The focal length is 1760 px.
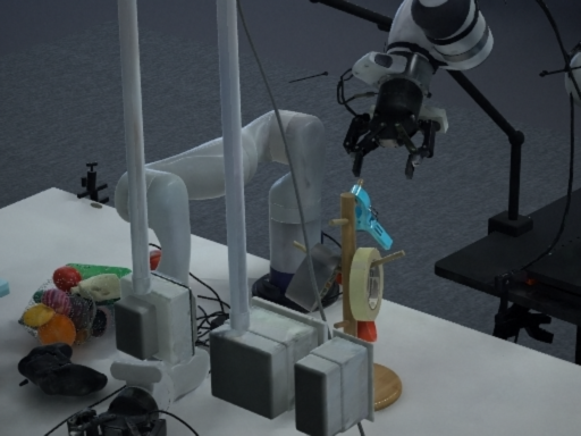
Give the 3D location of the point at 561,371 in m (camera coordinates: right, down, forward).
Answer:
(0.450, 0.256, 2.927)

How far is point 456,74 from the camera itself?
3255 mm

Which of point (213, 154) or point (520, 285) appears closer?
point (213, 154)

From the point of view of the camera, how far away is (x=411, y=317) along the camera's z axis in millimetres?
3128

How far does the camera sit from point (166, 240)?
274.4 cm

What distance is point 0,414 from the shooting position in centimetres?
285.1

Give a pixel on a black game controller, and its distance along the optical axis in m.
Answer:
(45, 365), 2.899 m

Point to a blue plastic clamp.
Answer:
(363, 215)

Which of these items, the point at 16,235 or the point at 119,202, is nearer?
the point at 119,202

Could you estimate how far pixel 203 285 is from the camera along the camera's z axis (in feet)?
10.743

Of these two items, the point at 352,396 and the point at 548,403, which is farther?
the point at 548,403

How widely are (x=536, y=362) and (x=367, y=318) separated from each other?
35.1 cm

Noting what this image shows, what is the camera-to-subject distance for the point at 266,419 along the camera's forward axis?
281.1cm

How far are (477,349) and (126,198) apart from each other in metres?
0.686

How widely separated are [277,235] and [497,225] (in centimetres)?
52.1

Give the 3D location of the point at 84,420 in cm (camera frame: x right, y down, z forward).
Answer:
(-32.2, 31.6, 275.2)

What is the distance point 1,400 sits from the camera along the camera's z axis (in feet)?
9.501

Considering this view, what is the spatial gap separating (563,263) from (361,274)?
59.5 cm

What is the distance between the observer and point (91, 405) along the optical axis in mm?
2859

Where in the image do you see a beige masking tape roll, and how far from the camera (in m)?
(367, 286), 2.766 m
